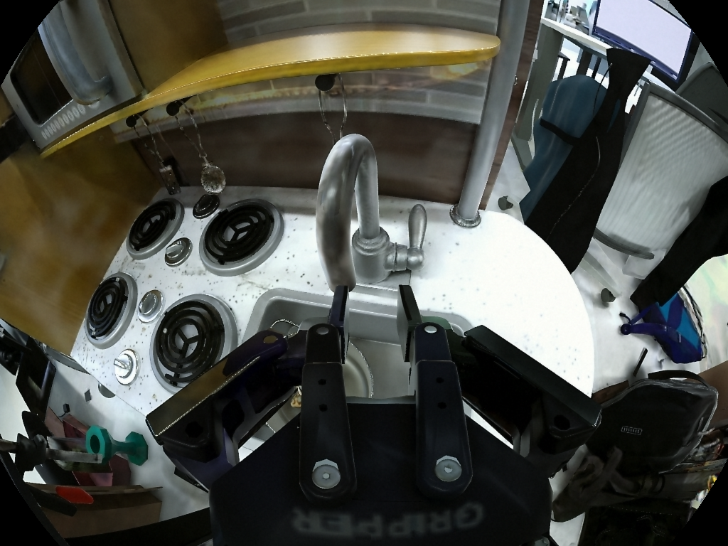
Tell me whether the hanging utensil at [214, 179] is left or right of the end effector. Measured against the claw, the hanging utensil at [214, 179] lies left.
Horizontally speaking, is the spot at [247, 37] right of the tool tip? no
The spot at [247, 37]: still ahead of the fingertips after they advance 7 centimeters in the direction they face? yes
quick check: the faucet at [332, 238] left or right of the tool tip Relative to the gripper, the faucet at [332, 238] is on the left.
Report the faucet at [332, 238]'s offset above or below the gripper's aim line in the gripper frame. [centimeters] The up/down offset of the faucet at [332, 238] from the tool axis, in the tool frame, is 3.2 centimeters up.
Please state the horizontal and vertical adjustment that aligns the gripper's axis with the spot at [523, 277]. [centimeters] The sideways and vertical offset from the gripper's axis to the spot at [523, 277] is 19.6 centimeters right and 5.9 centimeters down.
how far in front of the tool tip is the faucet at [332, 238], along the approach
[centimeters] To be level with the faucet at [332, 238], the gripper must still advance 1.0 centimeters.
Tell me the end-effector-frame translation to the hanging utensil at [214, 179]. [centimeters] The hand-frame displacement from the fingertips to the hanging utensil at [214, 179] is 21.8 centimeters left, 5.6 centimeters up and 24.4 centimeters forward.
